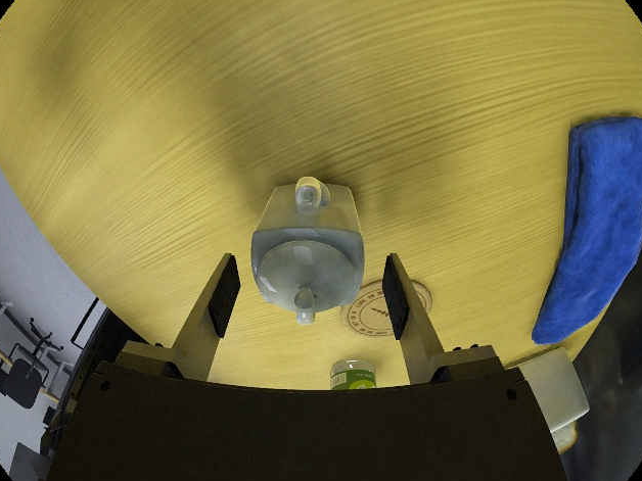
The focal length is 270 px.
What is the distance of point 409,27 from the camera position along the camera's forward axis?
0.398ft

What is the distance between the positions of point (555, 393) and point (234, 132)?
0.612 meters

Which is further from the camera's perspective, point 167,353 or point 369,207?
point 369,207

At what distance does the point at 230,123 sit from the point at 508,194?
0.225 meters

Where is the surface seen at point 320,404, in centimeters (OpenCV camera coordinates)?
(0.0, 4.7, 6.7)

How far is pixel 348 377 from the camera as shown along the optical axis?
311mm

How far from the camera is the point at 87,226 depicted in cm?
20.9

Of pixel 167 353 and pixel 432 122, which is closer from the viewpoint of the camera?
pixel 167 353

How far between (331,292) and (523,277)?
0.250m

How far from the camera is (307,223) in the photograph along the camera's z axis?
138 millimetres

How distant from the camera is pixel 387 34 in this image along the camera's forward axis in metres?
0.125

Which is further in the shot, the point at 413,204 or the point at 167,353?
the point at 413,204

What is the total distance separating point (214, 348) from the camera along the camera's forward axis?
0.117 m

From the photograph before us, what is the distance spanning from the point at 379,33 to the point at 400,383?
0.466m

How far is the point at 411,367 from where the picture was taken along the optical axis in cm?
10.5

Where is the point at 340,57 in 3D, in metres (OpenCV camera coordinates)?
(0.012, -0.111, 0.136)

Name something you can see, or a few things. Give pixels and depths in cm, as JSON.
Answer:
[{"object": "blue folded towel", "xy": [607, 234], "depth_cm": 17.6}, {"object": "teapot lid", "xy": [313, 283], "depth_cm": 14.2}]

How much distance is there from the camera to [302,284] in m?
0.142
